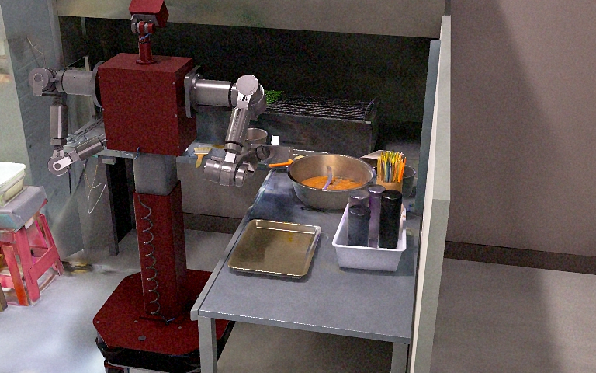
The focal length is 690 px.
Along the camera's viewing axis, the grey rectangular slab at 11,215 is 3.09 meters out.
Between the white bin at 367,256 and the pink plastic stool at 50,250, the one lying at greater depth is the pink plastic stool.
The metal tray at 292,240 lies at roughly 2.36 meters from the camera.
